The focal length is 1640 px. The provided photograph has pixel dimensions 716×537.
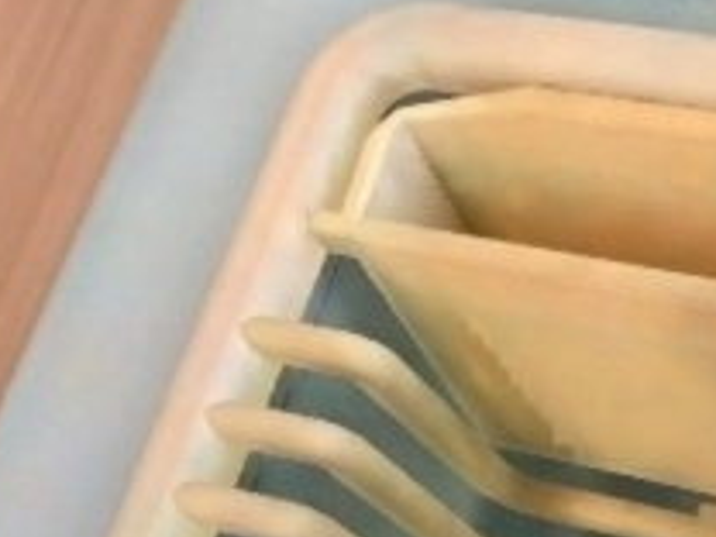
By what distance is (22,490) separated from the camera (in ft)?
0.531

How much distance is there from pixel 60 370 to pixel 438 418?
38mm

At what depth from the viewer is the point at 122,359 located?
16.5 cm

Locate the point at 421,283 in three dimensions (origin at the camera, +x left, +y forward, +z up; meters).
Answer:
(-0.006, 0.155, -0.001)

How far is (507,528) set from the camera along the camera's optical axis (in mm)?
199

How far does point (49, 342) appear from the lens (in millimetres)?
168

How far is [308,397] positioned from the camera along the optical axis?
0.164 metres

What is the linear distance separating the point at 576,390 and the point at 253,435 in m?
0.034

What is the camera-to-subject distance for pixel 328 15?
17.4 centimetres

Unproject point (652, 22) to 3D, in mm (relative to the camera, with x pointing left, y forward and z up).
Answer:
(-29, 160, 24)

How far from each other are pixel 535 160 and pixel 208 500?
45 millimetres

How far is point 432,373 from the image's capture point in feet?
0.609

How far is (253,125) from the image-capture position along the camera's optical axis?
0.171 m

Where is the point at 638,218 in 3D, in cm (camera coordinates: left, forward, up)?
(-2.8, 15.9, 0.5)

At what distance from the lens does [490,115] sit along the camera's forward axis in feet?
0.505
